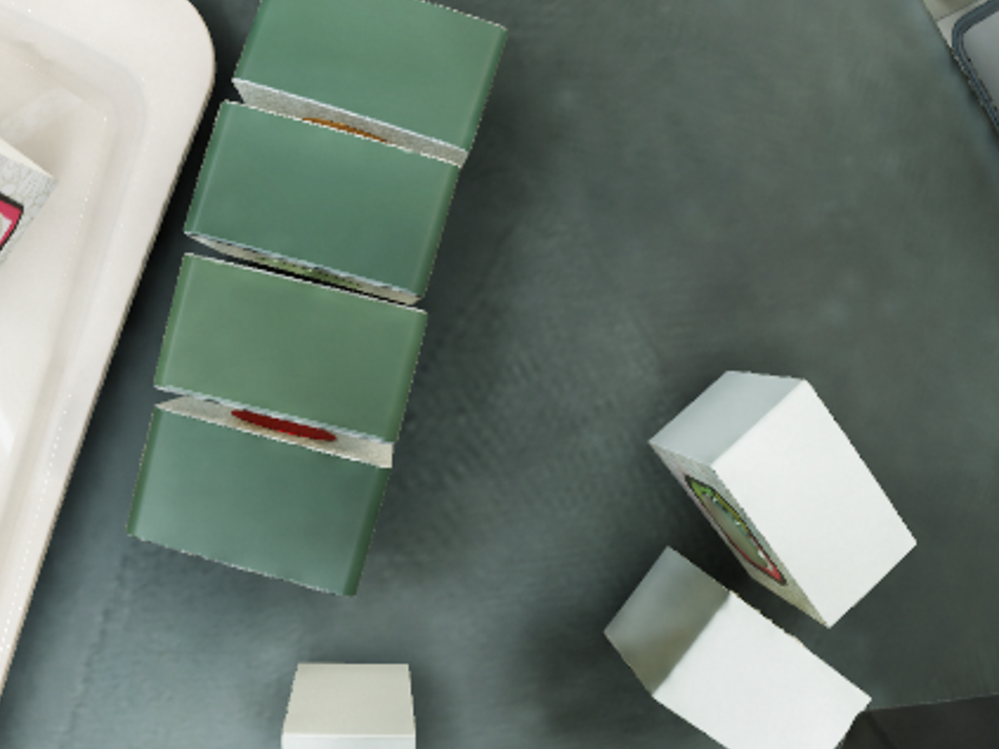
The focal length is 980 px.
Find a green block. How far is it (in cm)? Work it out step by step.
Location: (353, 187)
Edges: (201, 169), (441, 235)
Size in the image = √((441 − 201)² + (235 − 169)²) = 249 px
Actual size ≈ 3.7 cm
Depth = focal length × actual size ÷ size in the image = 980 × 3.7 ÷ 249 = 14.6 cm
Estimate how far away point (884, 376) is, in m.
0.18
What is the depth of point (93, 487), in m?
0.18
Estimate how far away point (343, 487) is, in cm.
14.5
